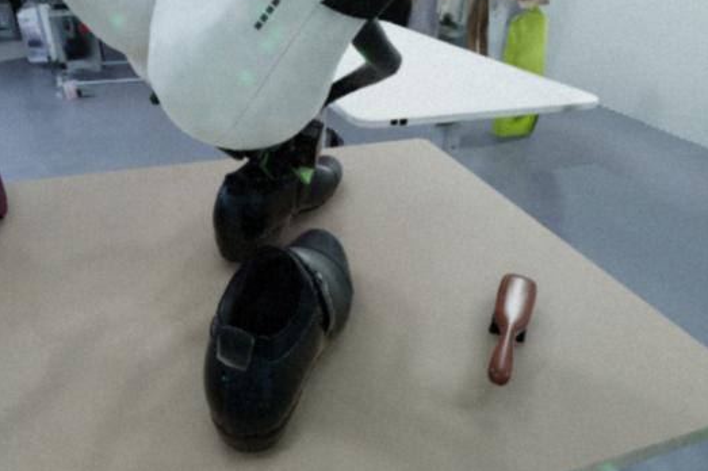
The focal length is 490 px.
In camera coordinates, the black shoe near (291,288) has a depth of 19.7 in.
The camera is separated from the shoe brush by 17.3 in.
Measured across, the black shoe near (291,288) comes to 3.7 in.
